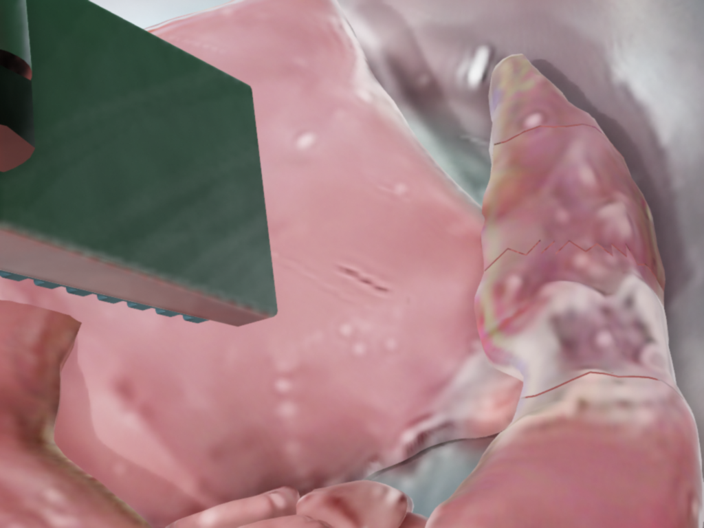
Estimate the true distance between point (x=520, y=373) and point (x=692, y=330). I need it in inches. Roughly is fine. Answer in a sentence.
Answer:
The segment joining point (x=520, y=373) and point (x=692, y=330) has a length of 2 in.
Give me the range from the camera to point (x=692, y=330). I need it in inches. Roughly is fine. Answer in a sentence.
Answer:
The z-distance from the camera to point (x=692, y=330) is 16 in.
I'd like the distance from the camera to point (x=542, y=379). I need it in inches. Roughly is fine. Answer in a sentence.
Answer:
Point (x=542, y=379) has a depth from the camera of 15 in.
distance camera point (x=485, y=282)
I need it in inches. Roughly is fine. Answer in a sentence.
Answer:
From the lens, point (x=485, y=282) is about 16 in away.
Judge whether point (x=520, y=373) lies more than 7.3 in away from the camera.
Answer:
yes
